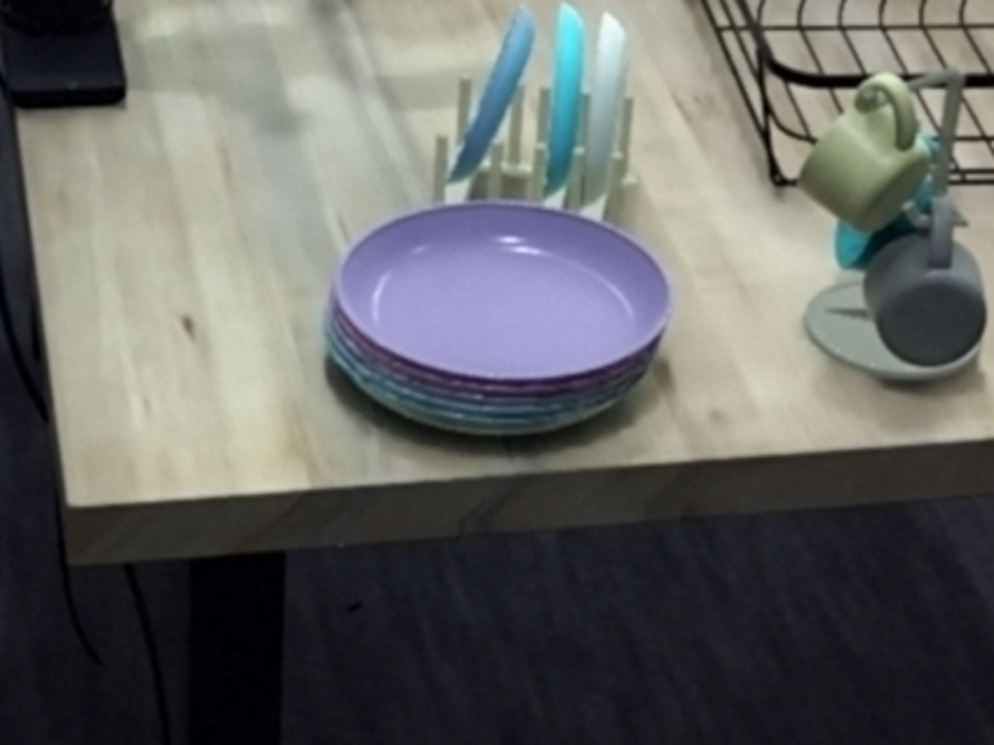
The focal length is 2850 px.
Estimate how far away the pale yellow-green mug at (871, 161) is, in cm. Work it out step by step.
Physical size ≈ 7.2 cm
Edges: (830, 215), (913, 107)
Size in the image = √((913 - 830)² + (215 - 107)²) = 136 px
Depth = focal length × physical size / size in the image = 2850 × 7.2 / 136 = 150.9 cm
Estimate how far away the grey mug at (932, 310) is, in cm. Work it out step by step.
Physical size ≈ 7.0 cm
Edges: (901, 239), (956, 362)
Size in the image = √((956 - 901)² + (362 - 239)²) = 135 px
Depth = focal length × physical size / size in the image = 2850 × 7.0 / 135 = 147.8 cm
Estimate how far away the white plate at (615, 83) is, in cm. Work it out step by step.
Physical size ≈ 10.2 cm
Edges: (595, 203), (616, 21)
Size in the image = √((616 - 595)² + (203 - 21)²) = 183 px
Depth = focal length × physical size / size in the image = 2850 × 10.2 / 183 = 158.9 cm
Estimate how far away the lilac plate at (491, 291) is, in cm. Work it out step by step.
Physical size ≈ 17.4 cm
Edges: (335, 294), (672, 294)
Size in the image = 672 - 335 = 337 px
Depth = focal length × physical size / size in the image = 2850 × 17.4 / 337 = 147.2 cm
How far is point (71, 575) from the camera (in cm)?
269.0
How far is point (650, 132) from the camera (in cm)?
172.5
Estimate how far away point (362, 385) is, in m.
1.435
